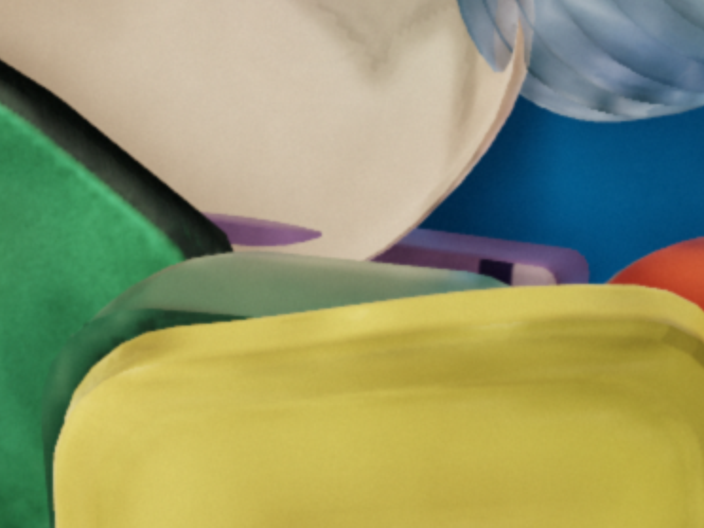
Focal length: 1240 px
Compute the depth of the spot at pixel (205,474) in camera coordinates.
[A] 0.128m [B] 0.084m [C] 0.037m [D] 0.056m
[A] 0.128m
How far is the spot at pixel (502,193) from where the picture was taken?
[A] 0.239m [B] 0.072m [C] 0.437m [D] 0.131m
[A] 0.239m
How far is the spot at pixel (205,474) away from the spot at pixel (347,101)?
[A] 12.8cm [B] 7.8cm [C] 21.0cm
[A] 12.8cm
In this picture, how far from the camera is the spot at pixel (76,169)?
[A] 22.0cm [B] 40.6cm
[A] 22.0cm
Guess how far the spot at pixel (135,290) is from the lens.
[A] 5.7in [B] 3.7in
[A] 5.7in
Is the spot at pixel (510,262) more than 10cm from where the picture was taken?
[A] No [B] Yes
[B] Yes
